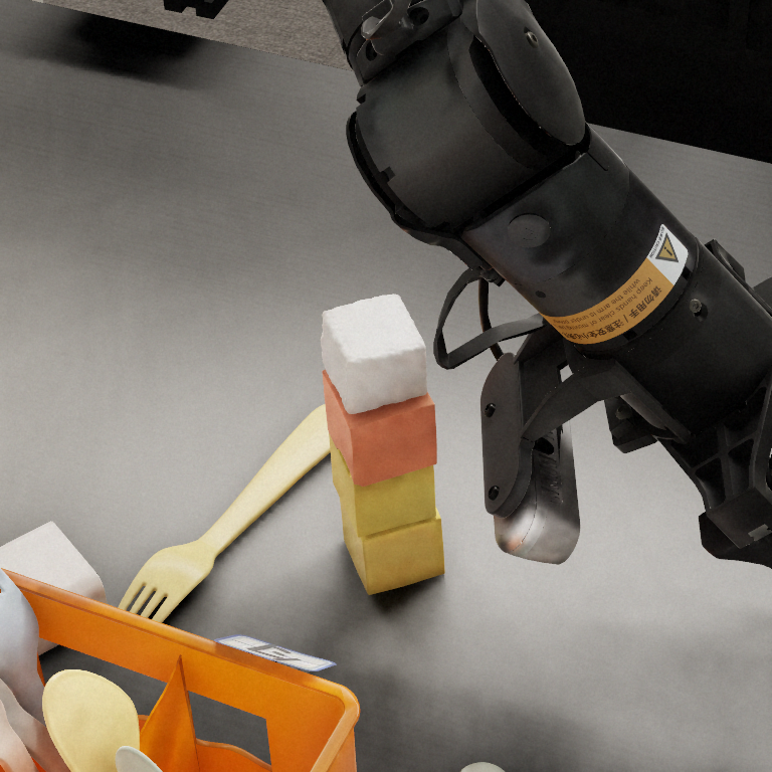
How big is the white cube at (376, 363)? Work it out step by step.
Actual span ≈ 4.1 cm
Endpoints: (358, 300), (388, 404)
Apparent span = √((388 - 358)² + (404 - 300)²) = 108 px
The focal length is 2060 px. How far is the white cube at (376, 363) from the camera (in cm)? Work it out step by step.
Depth = focal length · actual span / apparent span = 2060 · 4.1 / 108 = 78.2 cm
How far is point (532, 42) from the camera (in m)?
0.66
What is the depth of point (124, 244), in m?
1.02
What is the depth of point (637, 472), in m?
0.89
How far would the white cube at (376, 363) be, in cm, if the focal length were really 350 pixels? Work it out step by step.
Depth = focal length · actual span / apparent span = 350 · 4.1 / 108 = 13.3 cm
